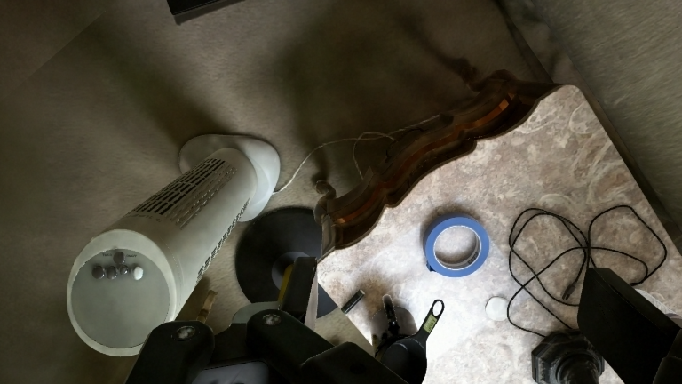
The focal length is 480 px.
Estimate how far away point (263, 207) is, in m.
1.34
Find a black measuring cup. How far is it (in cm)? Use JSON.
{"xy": [411, 364], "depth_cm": 77.2}
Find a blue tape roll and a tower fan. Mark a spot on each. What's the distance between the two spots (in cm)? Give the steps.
Blue tape roll: at (438, 266), depth ~ 79.6 cm
Tower fan: at (122, 280), depth ~ 63.2 cm
Difference in the image plane ~ 45.4 cm
Depth difference = 79.6 - 63.2 = 16.4 cm
Straight-line distance = sqrt(difference in the image plane**2 + depth difference**2) = sqrt(45.4**2 + 16.4**2) = 48.3 cm
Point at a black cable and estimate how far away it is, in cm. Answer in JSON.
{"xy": [570, 289], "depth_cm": 83.3}
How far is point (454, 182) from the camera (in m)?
0.79
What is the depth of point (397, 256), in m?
0.82
